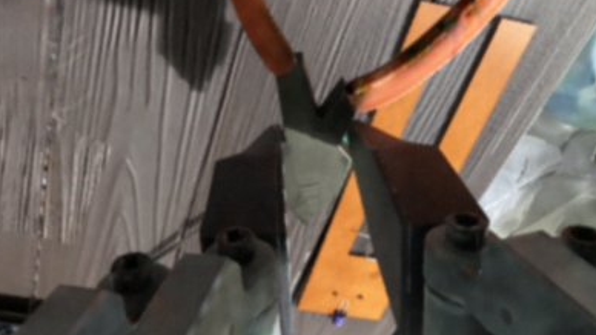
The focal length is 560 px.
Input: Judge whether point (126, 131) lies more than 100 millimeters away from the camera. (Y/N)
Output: Y
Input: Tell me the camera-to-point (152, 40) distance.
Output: ~175 millimeters
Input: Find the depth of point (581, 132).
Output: ~578 millimeters
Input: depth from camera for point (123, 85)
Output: ~184 millimeters
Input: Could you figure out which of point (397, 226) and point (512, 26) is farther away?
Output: point (512, 26)
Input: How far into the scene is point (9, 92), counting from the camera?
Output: ~183 millimeters
